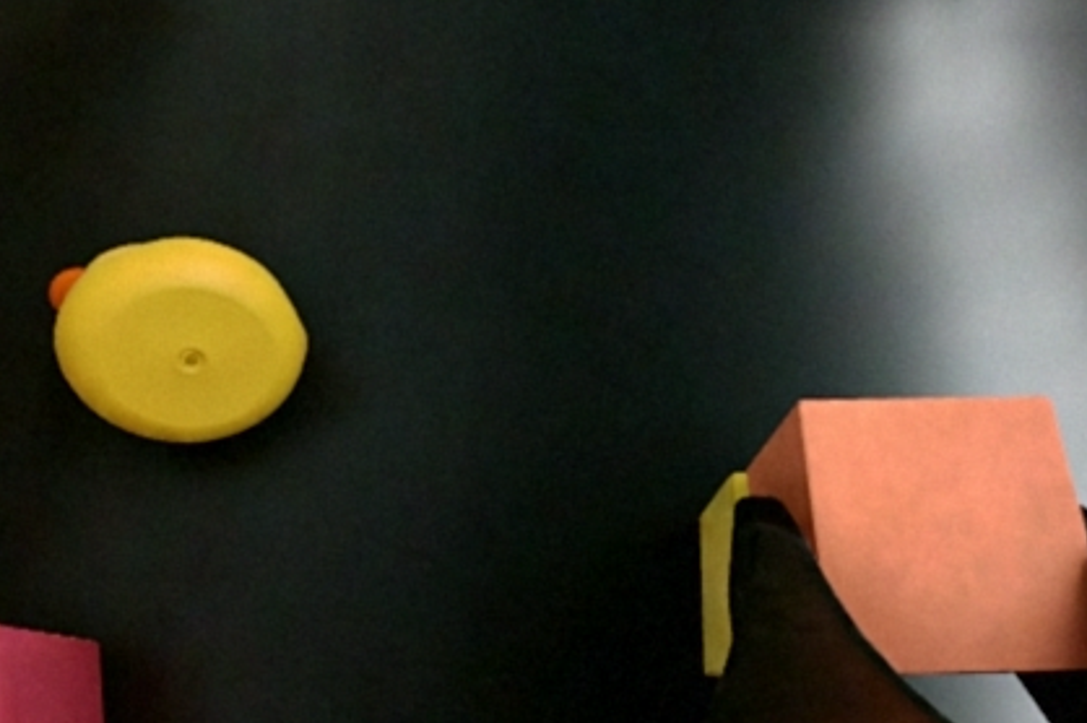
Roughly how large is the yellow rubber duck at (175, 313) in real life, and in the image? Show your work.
Actual size ≈ 4.5 cm
Opposite edges: (162, 239), (198, 442)
Apparent size = √((198 - 162)² + (442 - 239)²) = 206 px
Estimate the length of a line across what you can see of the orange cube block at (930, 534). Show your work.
Actual size ≈ 3.5 cm
Opposite edges: (928, 397), (934, 672)
Apparent size = √((934 - 928)² + (672 - 397)²) = 275 px
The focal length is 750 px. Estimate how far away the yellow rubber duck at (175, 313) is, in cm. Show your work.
Depth = focal length × actual size / apparent size = 750 × 4.5 / 206 = 16.4 cm
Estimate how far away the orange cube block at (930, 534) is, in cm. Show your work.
Depth = focal length × actual size / apparent size = 750 × 3.5 / 275 = 9.5 cm
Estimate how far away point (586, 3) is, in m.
0.231
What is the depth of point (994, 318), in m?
0.192
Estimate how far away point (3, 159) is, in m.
0.209
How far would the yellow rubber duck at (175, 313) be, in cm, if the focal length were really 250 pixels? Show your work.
Depth = focal length × actual size / apparent size = 250 × 4.5 / 206 = 5.5 cm
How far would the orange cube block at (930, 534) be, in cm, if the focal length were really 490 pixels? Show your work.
Depth = focal length × actual size / apparent size = 490 × 3.5 / 275 = 6.2 cm
